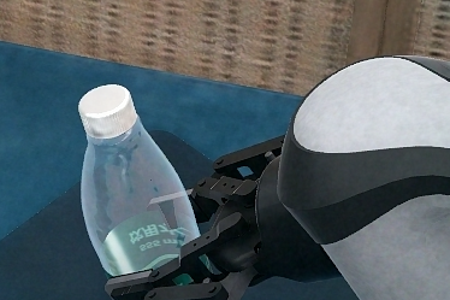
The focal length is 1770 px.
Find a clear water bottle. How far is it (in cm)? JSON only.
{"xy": [130, 165], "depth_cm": 101.3}
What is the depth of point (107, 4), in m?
1.790
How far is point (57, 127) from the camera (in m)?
1.361
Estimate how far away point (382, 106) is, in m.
0.781
